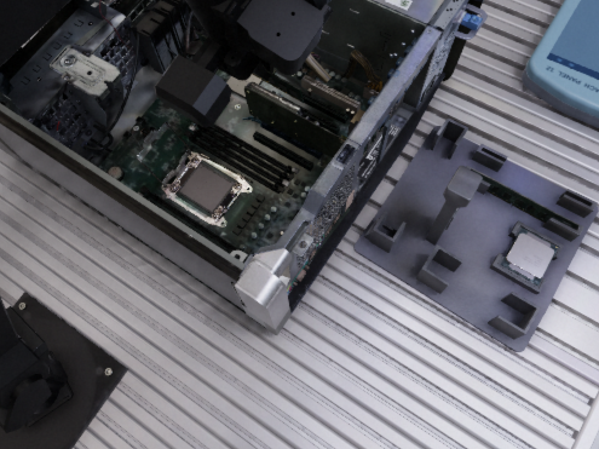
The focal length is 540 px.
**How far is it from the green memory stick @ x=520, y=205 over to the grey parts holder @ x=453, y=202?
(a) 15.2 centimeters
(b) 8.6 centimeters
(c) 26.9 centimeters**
a

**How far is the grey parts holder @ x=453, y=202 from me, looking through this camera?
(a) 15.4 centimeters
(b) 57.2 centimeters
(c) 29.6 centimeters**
b

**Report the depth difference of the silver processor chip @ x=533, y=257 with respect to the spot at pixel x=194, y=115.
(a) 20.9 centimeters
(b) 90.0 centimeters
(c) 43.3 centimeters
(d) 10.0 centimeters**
a

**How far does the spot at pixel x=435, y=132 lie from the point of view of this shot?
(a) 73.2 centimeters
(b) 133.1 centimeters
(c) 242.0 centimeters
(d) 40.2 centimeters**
a

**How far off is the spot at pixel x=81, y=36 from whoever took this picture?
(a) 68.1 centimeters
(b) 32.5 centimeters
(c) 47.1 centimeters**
a

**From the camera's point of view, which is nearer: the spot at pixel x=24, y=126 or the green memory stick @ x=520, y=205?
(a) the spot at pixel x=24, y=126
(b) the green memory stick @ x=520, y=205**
a

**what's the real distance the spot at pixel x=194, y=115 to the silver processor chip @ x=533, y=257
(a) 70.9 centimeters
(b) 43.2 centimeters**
b

